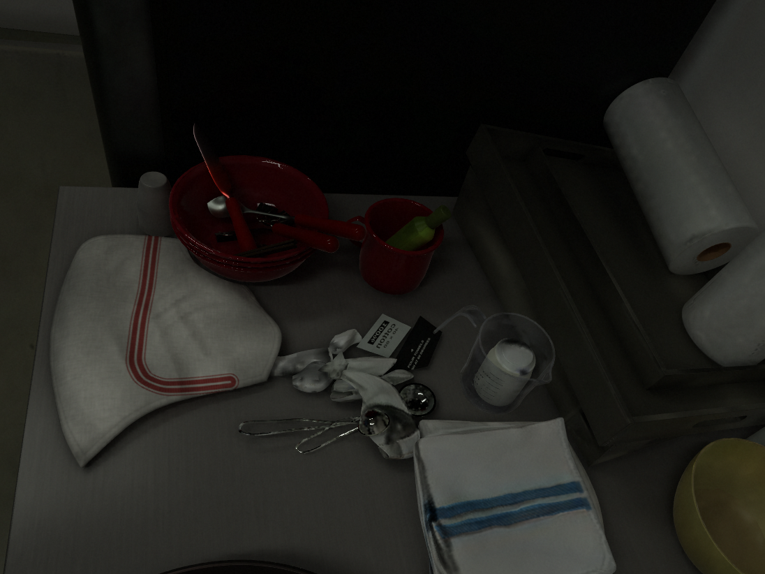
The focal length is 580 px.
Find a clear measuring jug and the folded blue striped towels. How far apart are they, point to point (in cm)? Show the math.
Clear measuring jug: pixel (484, 388), depth: about 59.4 cm
Folded blue striped towels: pixel (488, 494), depth: about 51.2 cm
Offset across the image: about 8.1 cm
Depth offset = 59.4 - 51.2 = 8.2 cm
Total distance = sqrt(offset across the image^2 + depth offset^2) = sqrt(8.1^2 + 8.2^2) = 11.5 cm
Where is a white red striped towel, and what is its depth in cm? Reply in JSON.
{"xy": [173, 322], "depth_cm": 56.3}
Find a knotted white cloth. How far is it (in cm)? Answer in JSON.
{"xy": [383, 343], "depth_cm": 63.6}
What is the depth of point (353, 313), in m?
0.660
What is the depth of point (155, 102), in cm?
64.5
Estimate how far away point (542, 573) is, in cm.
47.4
